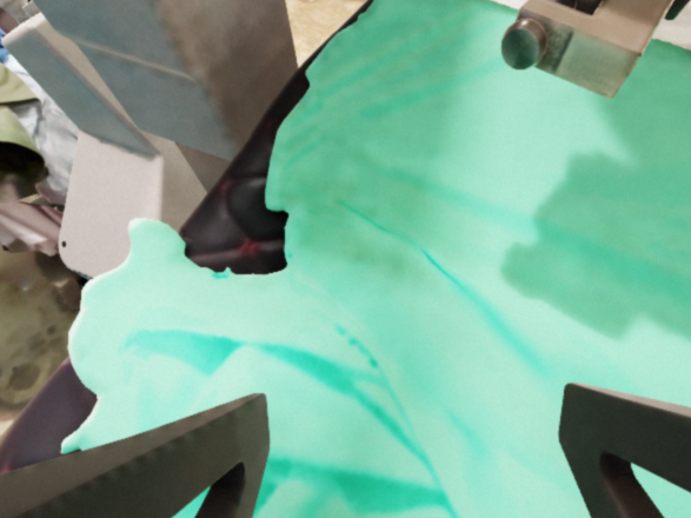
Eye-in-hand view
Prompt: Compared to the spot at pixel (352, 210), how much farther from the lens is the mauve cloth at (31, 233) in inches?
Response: ~24.1in

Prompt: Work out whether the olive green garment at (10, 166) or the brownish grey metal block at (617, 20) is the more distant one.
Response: The olive green garment

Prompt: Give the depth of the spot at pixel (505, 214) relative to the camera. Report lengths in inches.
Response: ~7.2in

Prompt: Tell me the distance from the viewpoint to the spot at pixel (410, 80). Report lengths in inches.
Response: ~9.4in

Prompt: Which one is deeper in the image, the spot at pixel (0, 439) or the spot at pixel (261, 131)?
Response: The spot at pixel (261, 131)

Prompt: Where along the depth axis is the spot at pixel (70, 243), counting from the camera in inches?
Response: ~27.7in

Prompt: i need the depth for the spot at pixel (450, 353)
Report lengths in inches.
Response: ~5.5in

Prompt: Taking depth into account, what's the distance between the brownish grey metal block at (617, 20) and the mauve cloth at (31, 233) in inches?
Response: ~38.4in

